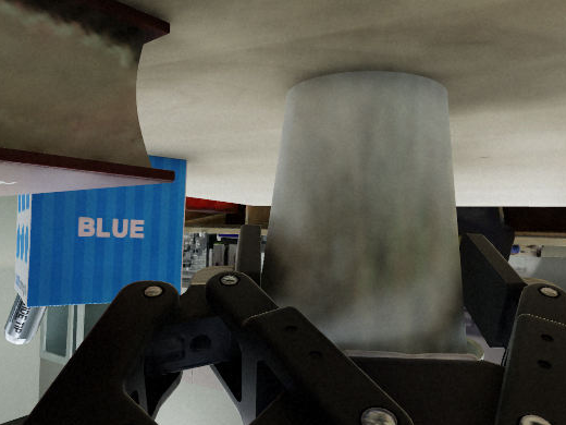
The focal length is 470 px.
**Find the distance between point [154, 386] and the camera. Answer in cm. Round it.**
Around 12 cm.

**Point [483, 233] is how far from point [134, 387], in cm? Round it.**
169 cm or so.

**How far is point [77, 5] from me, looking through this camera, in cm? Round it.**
Maybe 10 cm.

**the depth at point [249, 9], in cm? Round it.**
About 10 cm from the camera.

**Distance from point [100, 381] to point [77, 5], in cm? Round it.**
7 cm or so.

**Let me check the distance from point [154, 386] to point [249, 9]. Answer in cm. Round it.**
I'd say 9 cm.

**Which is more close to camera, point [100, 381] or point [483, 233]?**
Point [100, 381], by the look of it.

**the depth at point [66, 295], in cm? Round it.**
That's 27 cm.

